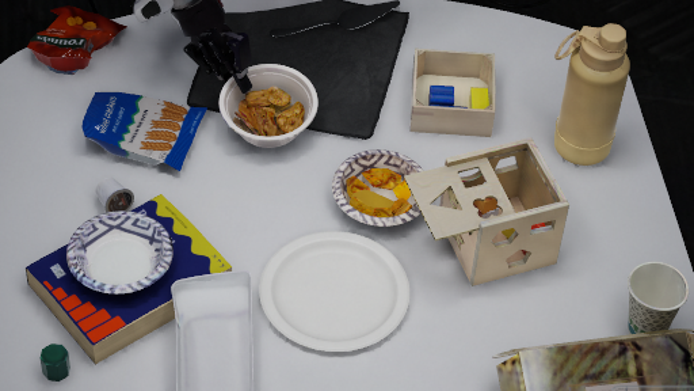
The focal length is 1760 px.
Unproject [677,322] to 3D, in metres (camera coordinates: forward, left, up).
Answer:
(2.605, -0.489, -0.188)

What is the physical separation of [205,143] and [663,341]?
0.795m

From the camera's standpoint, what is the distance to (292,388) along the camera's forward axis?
249.9 centimetres

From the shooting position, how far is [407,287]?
260.7cm

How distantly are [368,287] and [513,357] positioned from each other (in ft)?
0.907

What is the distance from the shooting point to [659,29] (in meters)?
4.068

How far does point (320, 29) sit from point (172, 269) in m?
0.595

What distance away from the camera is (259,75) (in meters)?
2.816

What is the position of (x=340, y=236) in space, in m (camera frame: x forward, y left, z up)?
(2.663, 0.009, -0.063)

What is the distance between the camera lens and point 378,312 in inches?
101.98

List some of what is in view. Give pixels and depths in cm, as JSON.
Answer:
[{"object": "patterned bowl", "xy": [141, 258], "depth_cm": 257.6}, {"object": "open wooden box", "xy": [433, 120], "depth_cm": 280.2}, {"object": "blue snack bag", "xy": [109, 117], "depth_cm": 276.8}, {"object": "white plate", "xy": [312, 277], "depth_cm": 262.7}, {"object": "tan water bottle", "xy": [579, 129], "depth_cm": 273.3}, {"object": "wooden shape sorter cube", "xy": [500, 255], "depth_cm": 259.5}]

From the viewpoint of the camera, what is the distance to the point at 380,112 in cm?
284.3

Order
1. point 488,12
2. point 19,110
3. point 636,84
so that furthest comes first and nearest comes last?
1. point 636,84
2. point 488,12
3. point 19,110

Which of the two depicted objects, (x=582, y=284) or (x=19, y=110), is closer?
(x=582, y=284)

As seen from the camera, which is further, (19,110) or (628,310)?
(19,110)

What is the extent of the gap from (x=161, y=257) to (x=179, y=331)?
0.120m

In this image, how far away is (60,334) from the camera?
254.1 cm

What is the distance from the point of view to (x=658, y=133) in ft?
12.648
